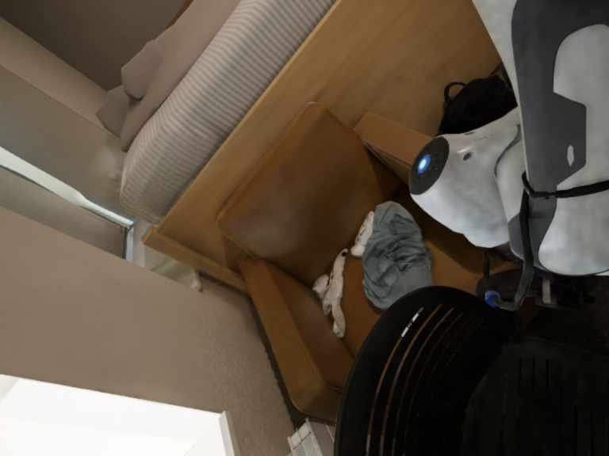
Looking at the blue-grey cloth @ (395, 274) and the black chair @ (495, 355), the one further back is the blue-grey cloth.
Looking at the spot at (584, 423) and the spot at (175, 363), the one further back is the spot at (175, 363).
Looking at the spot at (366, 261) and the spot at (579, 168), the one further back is the spot at (366, 261).
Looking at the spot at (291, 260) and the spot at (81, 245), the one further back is the spot at (291, 260).
